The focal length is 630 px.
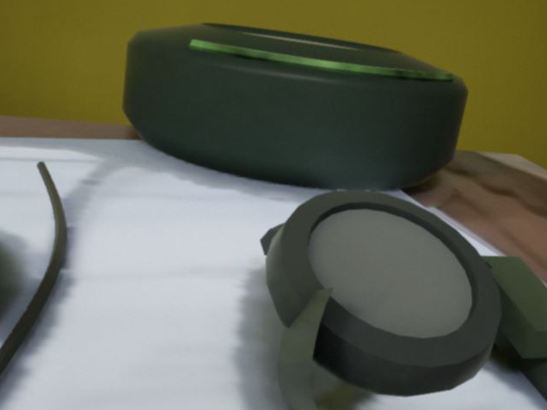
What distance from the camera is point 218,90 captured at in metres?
0.260

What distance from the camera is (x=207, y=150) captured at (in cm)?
27.1

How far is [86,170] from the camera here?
25.4cm

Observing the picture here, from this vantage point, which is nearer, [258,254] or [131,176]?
[258,254]

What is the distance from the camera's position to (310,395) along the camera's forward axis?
101 millimetres

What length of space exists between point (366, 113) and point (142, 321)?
0.148 metres

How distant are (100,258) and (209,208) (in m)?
0.062

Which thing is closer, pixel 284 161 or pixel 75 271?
pixel 75 271

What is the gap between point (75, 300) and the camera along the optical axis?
153mm

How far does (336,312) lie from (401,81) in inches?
7.02

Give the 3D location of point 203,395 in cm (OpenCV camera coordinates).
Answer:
(-1.4, 3.8, 12.5)

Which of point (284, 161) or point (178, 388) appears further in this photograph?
point (284, 161)

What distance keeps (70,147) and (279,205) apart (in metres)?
0.105

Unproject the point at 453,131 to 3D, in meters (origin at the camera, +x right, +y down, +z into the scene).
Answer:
(0.087, -0.035, 0.302)

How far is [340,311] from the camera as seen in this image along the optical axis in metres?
0.109

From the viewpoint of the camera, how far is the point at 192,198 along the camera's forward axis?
0.790ft

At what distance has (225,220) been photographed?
223 millimetres
